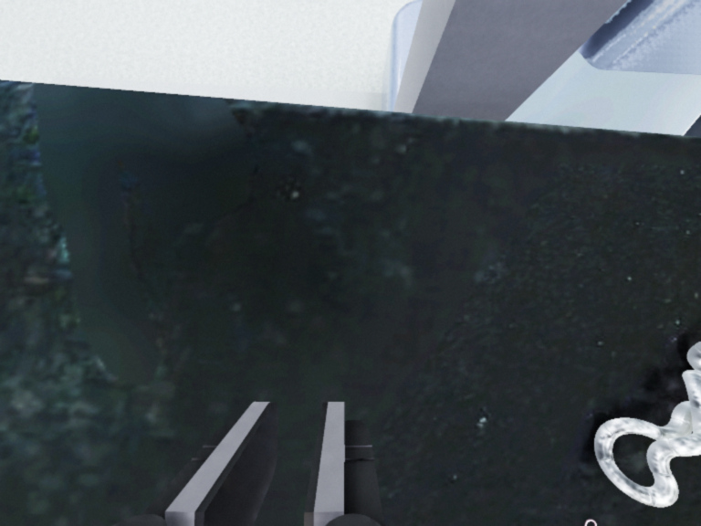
Quick one: depth of the point at (261, 183), in millimeters?
167mm
How far does the point at (533, 273) sit from the point at (17, 134), in millimeters?
375mm
I want to know how far the point at (1, 447) is from the camera. I need it in millimeters.
160mm
camera to the point at (447, 452) distance pls
I need it in millimeters.
160mm
distance camera the point at (383, 348)
I need it in millimeters.
163mm
Let me know the depth of the point at (533, 273). I need it in millimeters.
165mm
